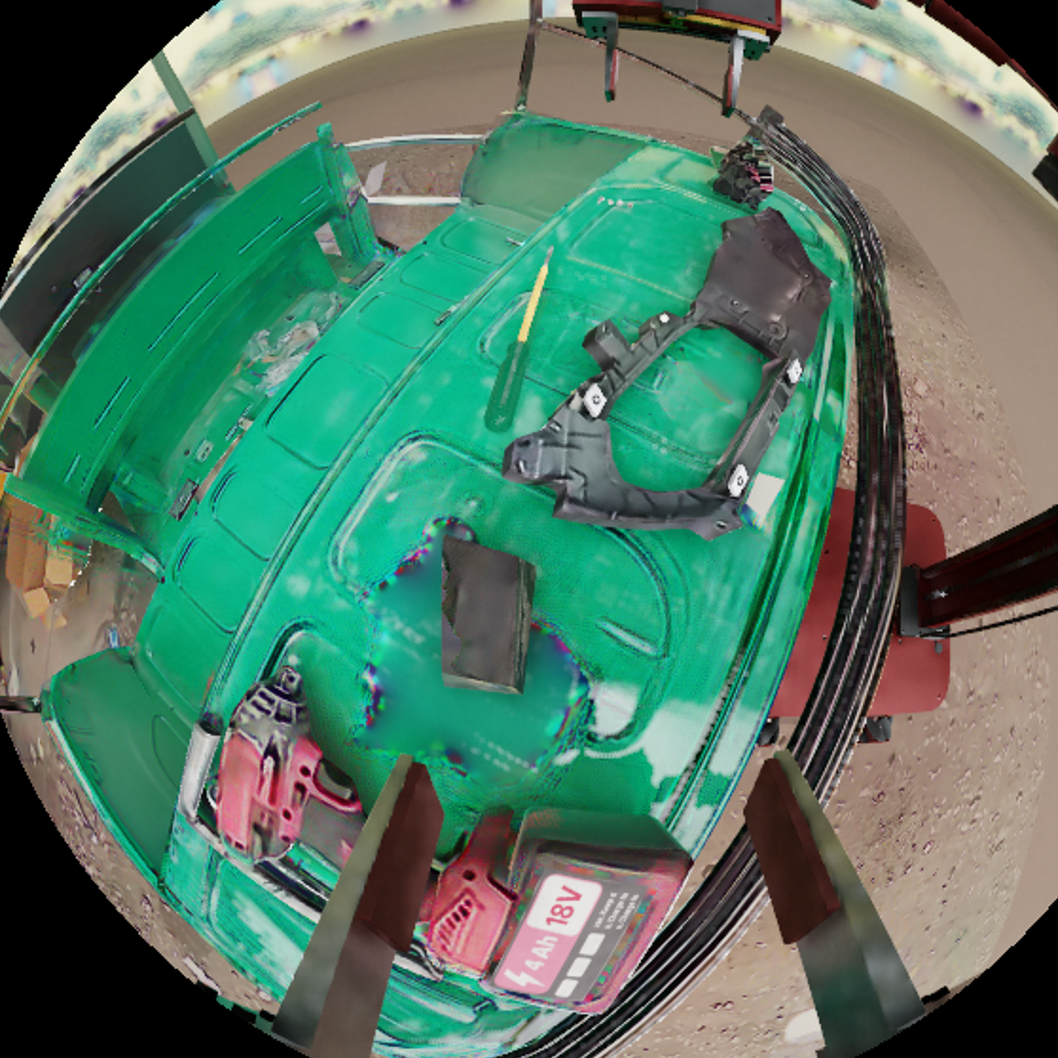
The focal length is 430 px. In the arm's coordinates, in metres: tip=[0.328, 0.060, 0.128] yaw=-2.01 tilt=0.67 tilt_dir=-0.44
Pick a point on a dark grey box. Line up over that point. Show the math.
Dark grey box: at (473, 579)
Where the gripper would land: (586, 719)
Offset right in the picture ≈ -0.063 m
Offset up in the picture ≈ 0.080 m
Picture right, in the arm's axes = (cos(yaw), sin(yaw)) = (cos(-2.01), sin(-2.01)) = (-0.425, -0.905)
Picture up, in the arm's axes = (-sin(yaw), cos(yaw)) = (0.905, -0.425)
Move = offset right · picture right + offset up · picture up = -0.063 · (-0.425, -0.905) + 0.080 · (0.905, -0.425) = (0.099, 0.023) m
New position = tip + move = (0.328, 0.060) + (0.099, 0.023) = (0.427, 0.083) m
Length of the move = √(0.099² + 0.023²) = 0.102 m
Lined up already (within 0.02 m)? 0.102 ≥ 0.02, so no
